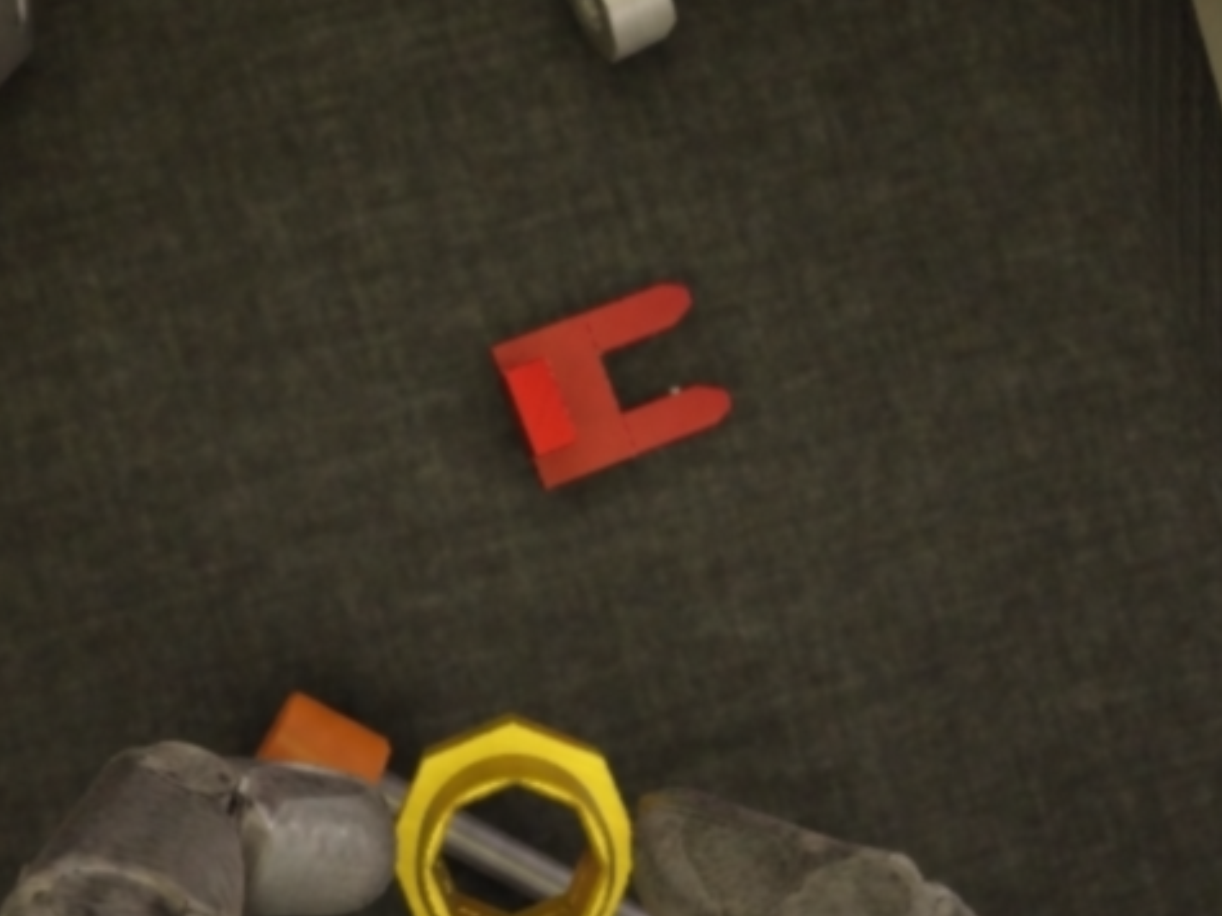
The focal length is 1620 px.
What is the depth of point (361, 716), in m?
0.298
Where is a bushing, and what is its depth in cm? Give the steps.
Location: (554, 775)
Endpoints: (403, 890), (619, 799)
Span in pixels = √((619 - 403)² + (890 - 799)²) = 234 px
True span ≈ 2.6 cm
Depth = focal length × true span / span in pixels = 1620 × 2.6 / 234 = 18.0 cm
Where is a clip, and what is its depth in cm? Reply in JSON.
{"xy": [546, 397], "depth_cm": 28.2}
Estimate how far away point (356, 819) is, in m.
0.171
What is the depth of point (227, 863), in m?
0.150
